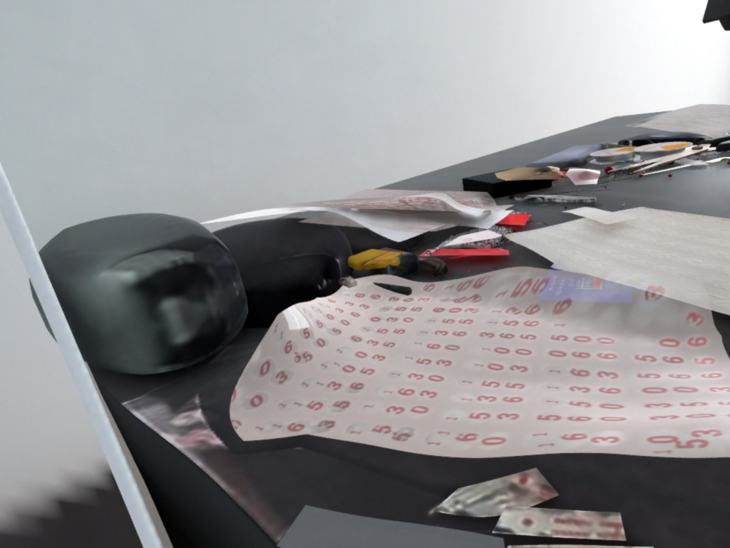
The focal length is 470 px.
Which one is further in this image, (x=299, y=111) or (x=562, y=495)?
(x=299, y=111)

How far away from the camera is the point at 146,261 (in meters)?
0.25

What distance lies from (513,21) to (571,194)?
0.93 metres

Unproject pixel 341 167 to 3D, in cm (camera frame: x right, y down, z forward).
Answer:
(-4.8, -22.2, 97.1)

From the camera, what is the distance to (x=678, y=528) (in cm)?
12.8

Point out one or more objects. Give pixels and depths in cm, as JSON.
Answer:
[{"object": "off-white patterned sheet", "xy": [701, 122], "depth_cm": 65.5}, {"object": "black box", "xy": [509, 185], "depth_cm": 55.2}]

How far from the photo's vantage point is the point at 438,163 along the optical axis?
3.728 feet

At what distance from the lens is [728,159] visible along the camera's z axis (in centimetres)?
50.3

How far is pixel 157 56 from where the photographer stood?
735 millimetres

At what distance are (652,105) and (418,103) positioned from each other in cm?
120.8

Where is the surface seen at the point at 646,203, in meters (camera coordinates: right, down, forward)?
(0.258, -0.065, 0.427)

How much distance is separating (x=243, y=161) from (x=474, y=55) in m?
0.67

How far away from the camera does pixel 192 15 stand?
0.76m

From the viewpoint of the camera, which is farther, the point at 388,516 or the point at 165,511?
the point at 165,511

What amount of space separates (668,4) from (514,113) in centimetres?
98.8

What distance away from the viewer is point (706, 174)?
48.5 centimetres

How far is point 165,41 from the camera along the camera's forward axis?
0.74 metres

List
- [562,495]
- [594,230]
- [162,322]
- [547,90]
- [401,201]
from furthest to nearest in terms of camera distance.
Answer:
1. [547,90]
2. [401,201]
3. [594,230]
4. [162,322]
5. [562,495]
